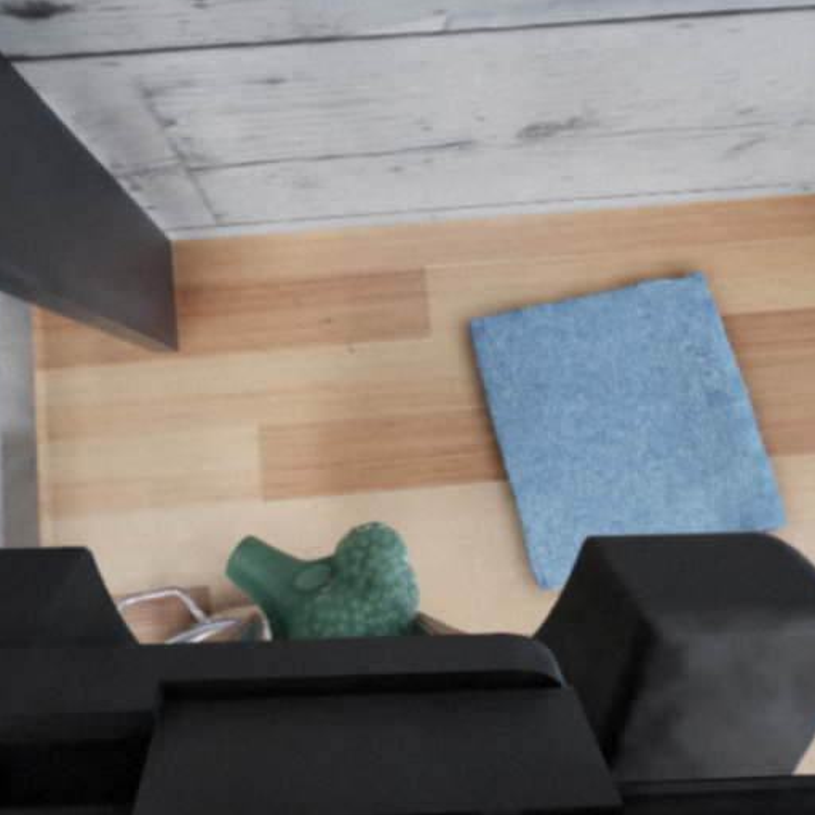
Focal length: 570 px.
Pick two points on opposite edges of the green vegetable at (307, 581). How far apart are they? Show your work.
Physical span ≈ 4.8 cm
Opposite edges: (233, 584), (415, 577)
Apparent span = √((415 − 233)² + (584 − 577)²) = 182 px
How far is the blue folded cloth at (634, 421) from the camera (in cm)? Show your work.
Physical span ≈ 10.0 cm
Opposite edges: (501, 457), (747, 391)
Apparent span = √((747 − 501)² + (457 − 391)²) = 255 px
Distance from the camera = focal length × physical span ÷ apparent span = 570 × 10.0 ÷ 255 = 22.4 cm
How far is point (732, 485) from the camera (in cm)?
22.0
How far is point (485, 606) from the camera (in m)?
0.222
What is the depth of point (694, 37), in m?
0.125
